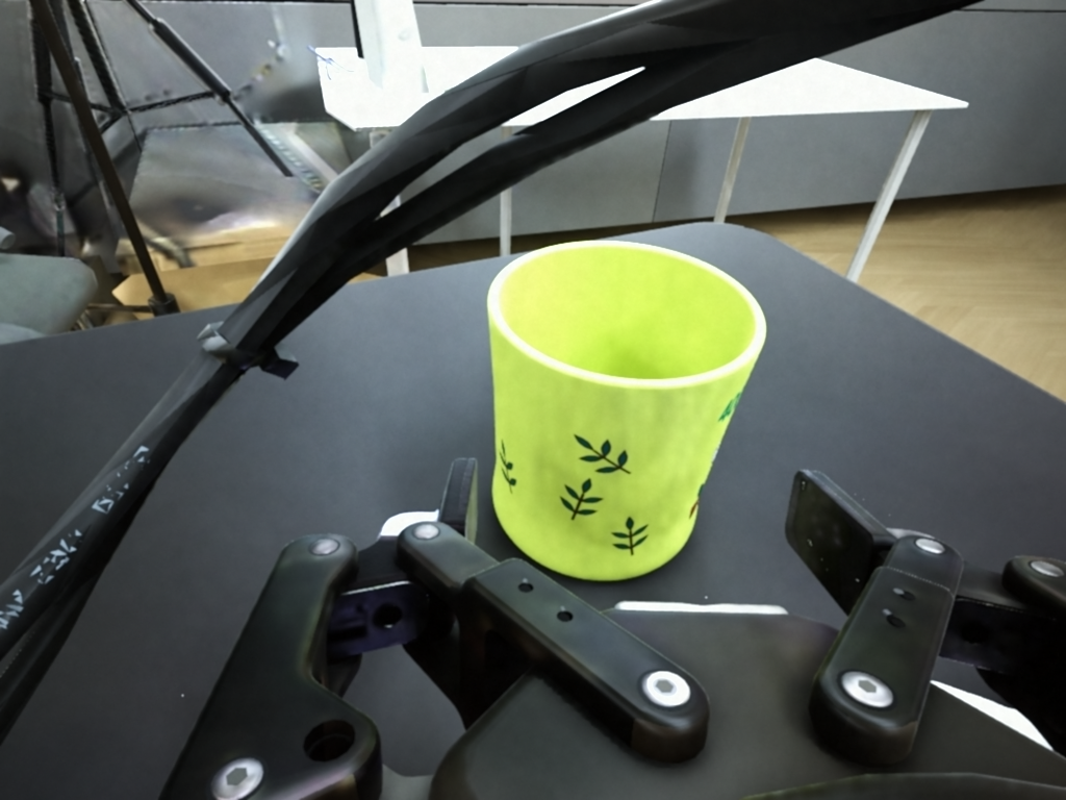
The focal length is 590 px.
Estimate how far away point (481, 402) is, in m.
0.29
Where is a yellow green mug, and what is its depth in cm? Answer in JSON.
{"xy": [610, 321], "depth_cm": 23.6}
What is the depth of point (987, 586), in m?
0.11
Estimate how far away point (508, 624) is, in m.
0.09
